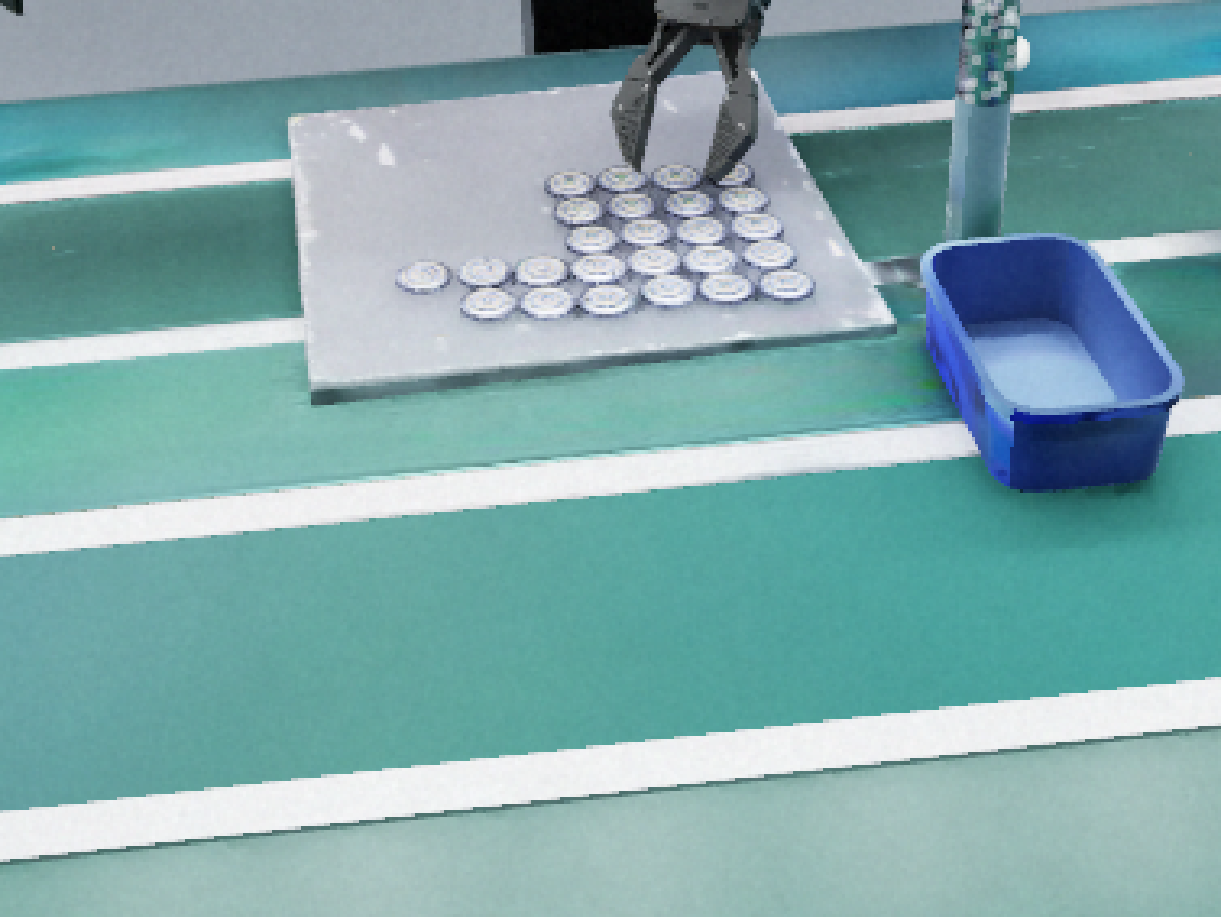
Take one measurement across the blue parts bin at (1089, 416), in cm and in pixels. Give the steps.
Actual span: about 14.5 cm
Edges: (956, 404), (1140, 312)
Span in the image = sqrt((1140 - 956)^2 + (404 - 312)^2) = 206 px
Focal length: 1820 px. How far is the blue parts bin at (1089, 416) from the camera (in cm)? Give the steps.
Distance from the camera = focal length * actual span / span in the image = 1820 * 14.5 / 206 = 128.1 cm
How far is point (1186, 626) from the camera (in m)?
1.143
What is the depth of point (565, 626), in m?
1.171
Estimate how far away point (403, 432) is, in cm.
135.3
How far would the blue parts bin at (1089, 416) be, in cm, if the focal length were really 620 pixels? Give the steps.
Distance from the camera = focal length * actual span / span in the image = 620 * 14.5 / 206 = 43.6 cm
